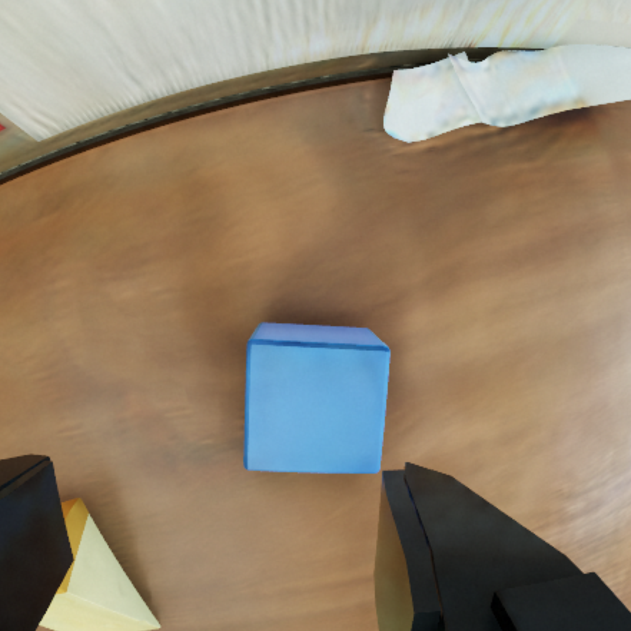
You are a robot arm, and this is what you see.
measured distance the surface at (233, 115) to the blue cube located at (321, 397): 76 millimetres
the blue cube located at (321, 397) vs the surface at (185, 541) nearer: The blue cube located at (321, 397)
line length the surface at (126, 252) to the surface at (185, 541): 87 millimetres
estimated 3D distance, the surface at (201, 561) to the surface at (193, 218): 102 millimetres
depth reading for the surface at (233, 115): 116 millimetres
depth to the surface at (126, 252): 119 millimetres
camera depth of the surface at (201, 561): 130 millimetres
